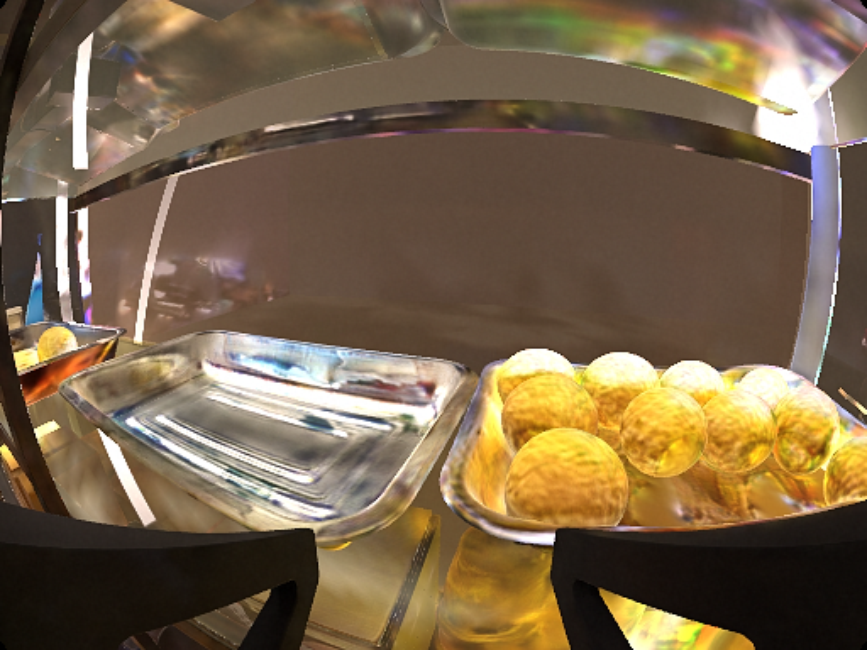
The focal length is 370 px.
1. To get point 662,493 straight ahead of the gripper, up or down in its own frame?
down
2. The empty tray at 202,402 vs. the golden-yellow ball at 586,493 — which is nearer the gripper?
golden-yellow ball
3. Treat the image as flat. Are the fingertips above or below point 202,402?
below
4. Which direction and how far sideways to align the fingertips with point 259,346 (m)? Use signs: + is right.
-0.163
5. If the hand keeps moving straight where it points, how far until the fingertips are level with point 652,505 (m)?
0.087
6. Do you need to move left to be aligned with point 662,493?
no
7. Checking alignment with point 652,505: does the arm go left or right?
right
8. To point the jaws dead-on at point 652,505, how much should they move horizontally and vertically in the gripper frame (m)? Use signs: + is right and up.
0.116, -0.035
